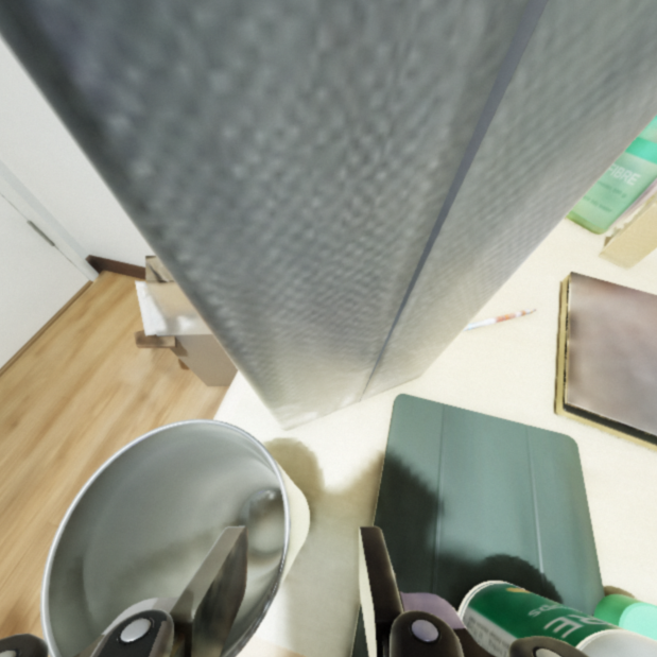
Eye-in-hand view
Along the viewing direction, how far away is pixel (249, 445)?
a. 114 mm
b. 36 mm
c. 64 mm
=> a
Which of these is closer to the viewer: pixel (427, 526) or pixel (125, 336)?
a. pixel (125, 336)
b. pixel (427, 526)
=> b
Need depth of pixel (36, 454) from the camera.
a. 972 mm
b. 2375 mm
c. 1519 mm
d. 622 mm
=> a
is pixel (387, 562) closer than 27 mm to the camera
a. Yes
b. No
=> b
Between pixel (387, 562) and pixel (304, 384), what's the distance?
a. 137 mm
b. 223 mm
c. 363 mm
=> a
Compare the depth of pixel (144, 586) and pixel (304, 384); which is closer to the camera?
a. pixel (304, 384)
b. pixel (144, 586)
=> b
Judging from the image, how far is pixel (144, 586) from pixel (125, 336)?
a. 3200 mm
b. 1487 mm
c. 14819 mm
d. 6886 mm
=> b
